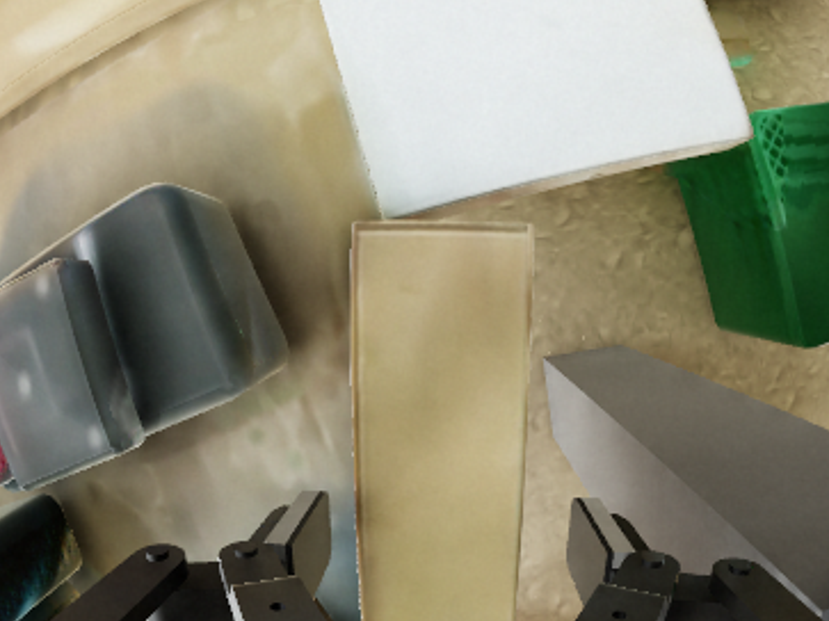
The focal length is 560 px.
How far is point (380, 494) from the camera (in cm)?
15.1
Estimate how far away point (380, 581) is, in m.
0.156
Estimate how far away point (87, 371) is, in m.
0.108
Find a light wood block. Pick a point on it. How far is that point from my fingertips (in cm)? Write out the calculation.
Where the fingertips would meet: pixel (449, 527), depth ≈ 15.1 cm
Light wood block: pixel (469, 400), depth ≈ 14.7 cm
Forward = object depth − fingertip depth = 14.7 − 15.1 = -0.4 cm
Right of the fingertips ≈ 0.5 cm
Down from the fingertips ≈ -3.6 cm
Total distance = √(forward² + right² + down²) = √((-0.4)² + 0.5² + (-3.6)²) = 3.7 cm
